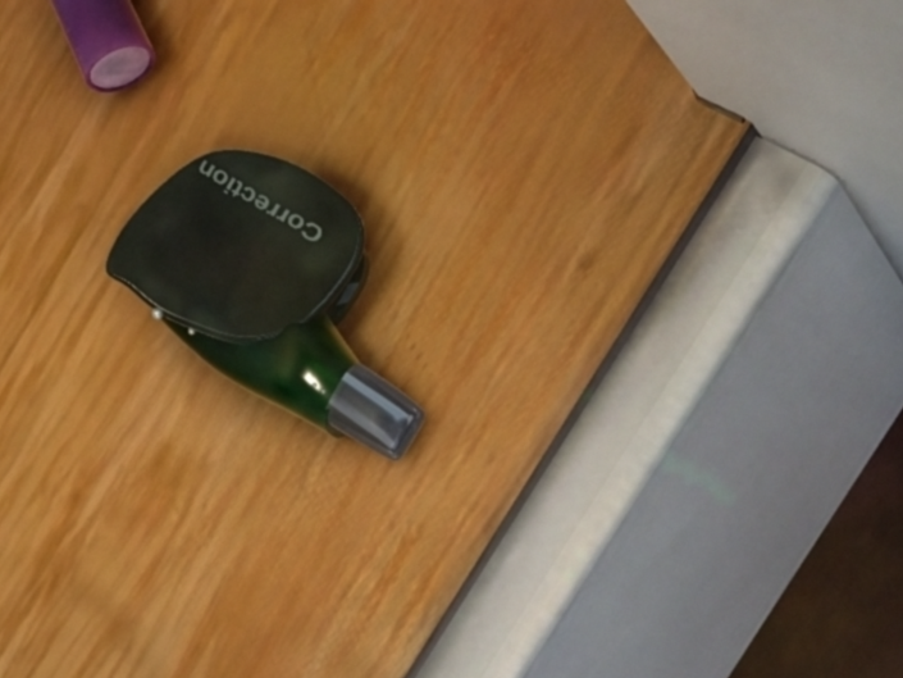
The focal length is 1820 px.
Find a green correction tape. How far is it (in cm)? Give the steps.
Location: (292, 256)
Edges: (232, 381), (358, 214)
Span in the image = sqrt((358 - 232)**2 + (381 - 214)**2) = 209 px
Actual span ~ 4.6 cm
Distance = focal length * actual span / span in the image = 1820 * 4.6 / 209 = 40.1 cm
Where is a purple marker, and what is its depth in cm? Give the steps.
Location: (103, 32)
Edges: (72, 51), (139, 21)
Span in the image = sqrt((139 - 72)**2 + (51 - 21)**2) = 73 px
Actual span ~ 1.8 cm
Distance = focal length * actual span / span in the image = 1820 * 1.8 / 73 = 44.9 cm
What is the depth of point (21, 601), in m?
0.44
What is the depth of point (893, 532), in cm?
105.7
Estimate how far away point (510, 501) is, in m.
0.38
